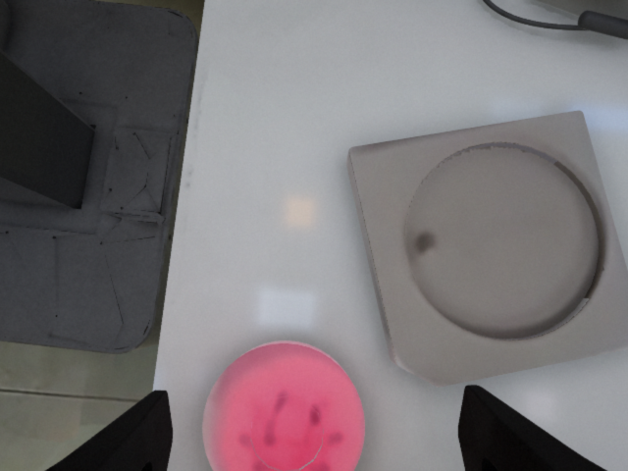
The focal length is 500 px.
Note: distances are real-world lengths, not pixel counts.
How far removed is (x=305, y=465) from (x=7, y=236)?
67.8 cm

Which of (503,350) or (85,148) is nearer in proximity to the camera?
(503,350)

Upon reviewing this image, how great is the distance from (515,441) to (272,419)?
85 mm

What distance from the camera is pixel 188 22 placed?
2.387 ft

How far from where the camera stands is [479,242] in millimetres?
163

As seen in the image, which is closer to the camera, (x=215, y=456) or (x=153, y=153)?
(x=215, y=456)

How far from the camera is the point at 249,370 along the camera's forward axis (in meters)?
0.151

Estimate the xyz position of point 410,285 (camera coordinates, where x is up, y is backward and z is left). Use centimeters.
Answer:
(-1.5, -15.7, -3.0)

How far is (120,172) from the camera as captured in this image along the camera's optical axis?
694mm

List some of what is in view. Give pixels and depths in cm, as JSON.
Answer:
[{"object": "grey square mold", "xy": [519, 241], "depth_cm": 16.3}]

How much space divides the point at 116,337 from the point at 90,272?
95mm

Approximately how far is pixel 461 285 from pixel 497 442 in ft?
0.244

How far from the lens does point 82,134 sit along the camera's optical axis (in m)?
0.670

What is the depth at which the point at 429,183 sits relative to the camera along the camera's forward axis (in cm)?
16.5

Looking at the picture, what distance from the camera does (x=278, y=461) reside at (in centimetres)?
15.0

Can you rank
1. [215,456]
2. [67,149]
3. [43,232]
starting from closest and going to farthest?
[215,456]
[67,149]
[43,232]

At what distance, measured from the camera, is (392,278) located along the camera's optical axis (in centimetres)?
15.7

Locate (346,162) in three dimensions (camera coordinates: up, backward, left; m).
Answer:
(0.025, -0.173, -0.011)
